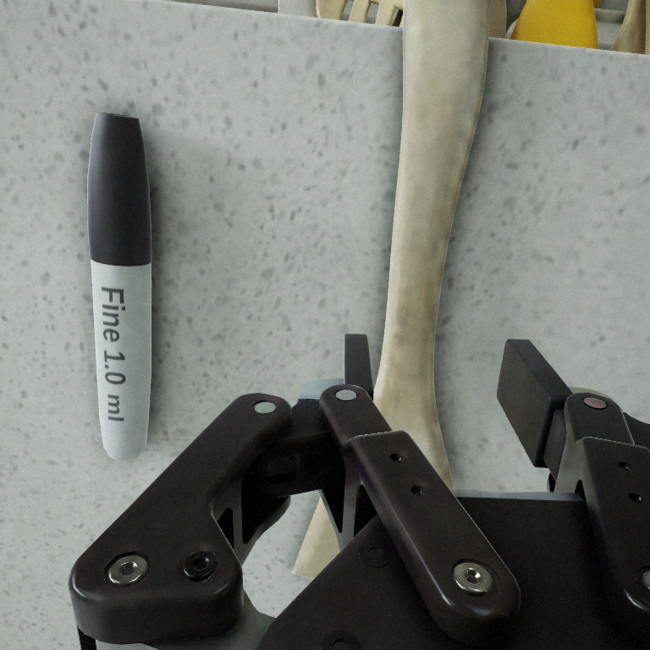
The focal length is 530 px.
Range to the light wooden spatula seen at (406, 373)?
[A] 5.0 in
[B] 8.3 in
B
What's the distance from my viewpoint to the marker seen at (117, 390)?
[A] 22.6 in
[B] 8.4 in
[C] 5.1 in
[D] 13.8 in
B
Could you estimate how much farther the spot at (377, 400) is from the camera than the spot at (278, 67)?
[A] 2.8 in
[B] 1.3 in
B
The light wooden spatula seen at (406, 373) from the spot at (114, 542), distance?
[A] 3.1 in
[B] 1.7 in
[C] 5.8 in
C
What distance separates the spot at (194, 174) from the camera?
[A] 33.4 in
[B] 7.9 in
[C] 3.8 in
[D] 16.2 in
B
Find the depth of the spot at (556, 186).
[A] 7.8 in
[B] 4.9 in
A
